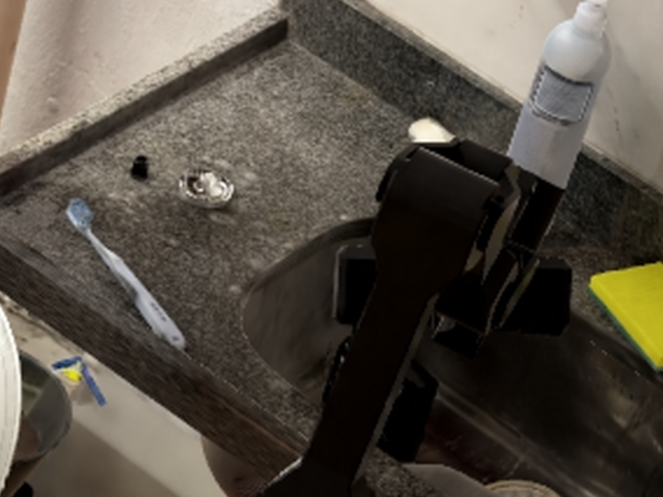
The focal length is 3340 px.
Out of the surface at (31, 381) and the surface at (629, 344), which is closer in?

Going with the surface at (629, 344).

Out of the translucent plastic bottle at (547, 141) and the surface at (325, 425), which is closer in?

Going with the surface at (325, 425).

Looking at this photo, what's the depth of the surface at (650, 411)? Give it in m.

Depth: 2.79 m.

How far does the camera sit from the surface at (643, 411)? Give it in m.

Roughly 2.79 m.

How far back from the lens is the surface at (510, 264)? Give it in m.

Somewhere near 2.44 m.

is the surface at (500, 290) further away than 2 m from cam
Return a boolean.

true

